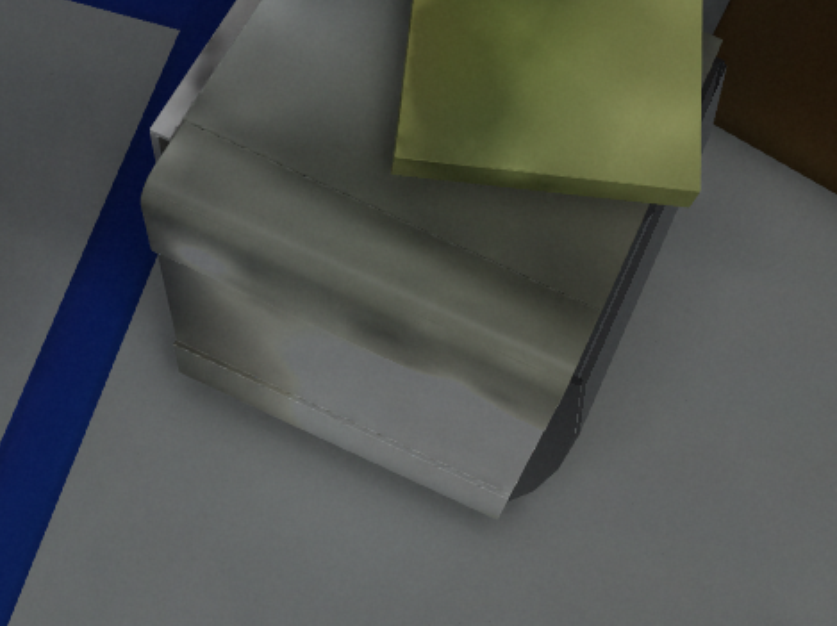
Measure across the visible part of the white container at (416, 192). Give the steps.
True span: about 12.7 cm
Edges: (180, 83), (639, 295)
Span in pixels = sqrt((639 - 180)^2 + (295 - 83)^2) = 506 px
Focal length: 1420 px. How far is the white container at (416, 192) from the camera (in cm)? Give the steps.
Depth = focal length * true span / span in pixels = 1420 * 12.7 / 506 = 35.6 cm
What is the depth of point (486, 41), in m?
0.361
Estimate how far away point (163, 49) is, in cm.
51.6
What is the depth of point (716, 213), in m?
0.523
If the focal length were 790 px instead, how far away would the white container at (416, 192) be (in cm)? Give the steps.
Depth = focal length * true span / span in pixels = 790 * 12.7 / 506 = 19.8 cm
